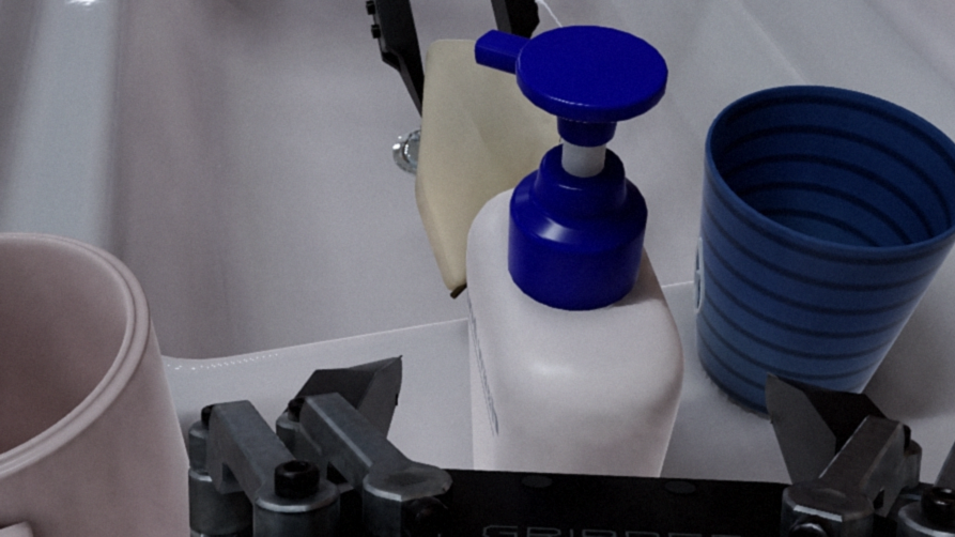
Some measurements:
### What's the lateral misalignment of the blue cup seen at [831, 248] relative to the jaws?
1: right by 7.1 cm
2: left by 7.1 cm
1: right by 7.1 cm

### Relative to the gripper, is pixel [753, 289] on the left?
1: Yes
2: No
2: No

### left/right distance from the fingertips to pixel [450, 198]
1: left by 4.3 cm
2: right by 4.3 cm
1: left by 4.3 cm

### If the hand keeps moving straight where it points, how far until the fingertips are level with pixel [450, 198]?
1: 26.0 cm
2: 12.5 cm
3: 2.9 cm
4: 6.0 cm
2: 12.5 cm

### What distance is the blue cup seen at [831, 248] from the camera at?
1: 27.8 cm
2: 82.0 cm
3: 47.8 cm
1: 27.8 cm

